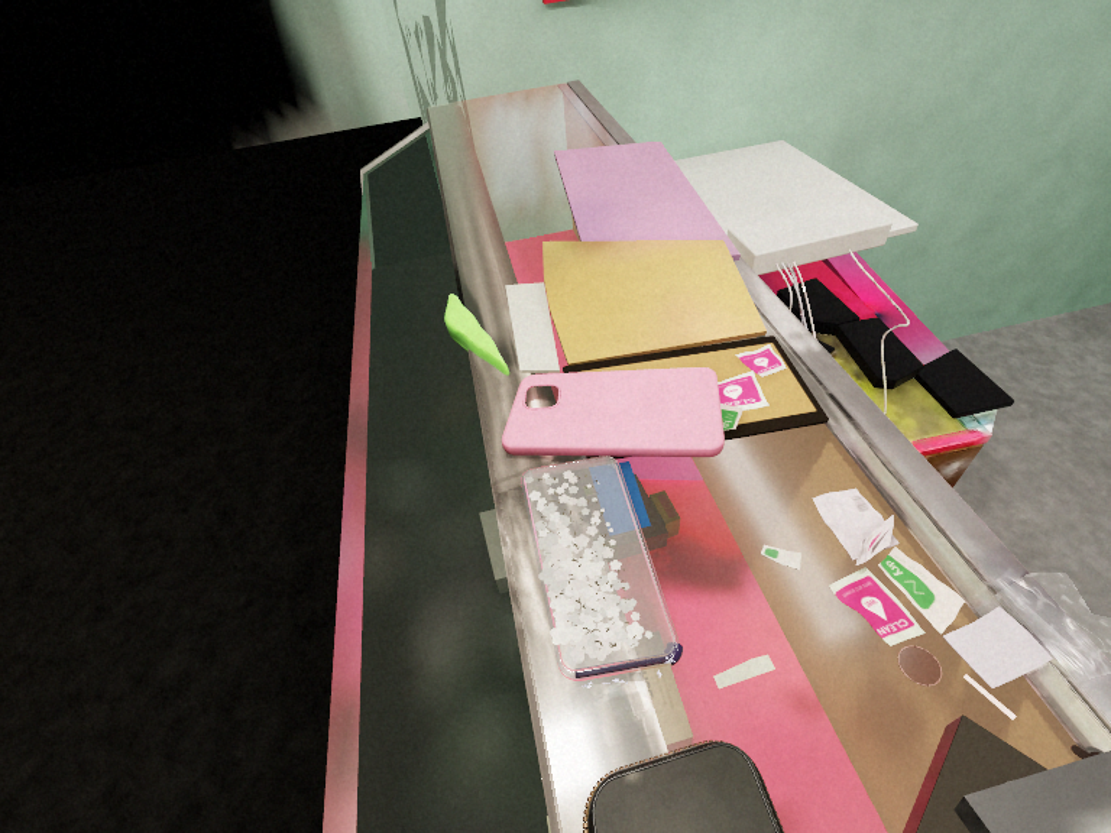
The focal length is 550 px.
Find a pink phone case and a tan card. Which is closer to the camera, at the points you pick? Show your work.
Pink phone case: pixel (640, 402), depth ≈ 40.2 cm
Tan card: pixel (679, 298), depth ≈ 49.6 cm
Depths: 40.2 < 49.6
Closer: pink phone case
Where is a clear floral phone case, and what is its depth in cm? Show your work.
Pixel: (624, 612)
Edges: (541, 579), (650, 557)
Span in the image = √((650 − 541)² + (579 − 557)²) = 111 px
Physical span ≈ 6.5 cm
Depth = focal length × physical span / span in the image = 550 × 6.5 / 111 = 32.2 cm
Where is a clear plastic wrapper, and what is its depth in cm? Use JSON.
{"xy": [1059, 609], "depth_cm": 28.8}
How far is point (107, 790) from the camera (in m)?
1.238
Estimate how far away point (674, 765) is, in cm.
22.5
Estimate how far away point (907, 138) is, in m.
1.397
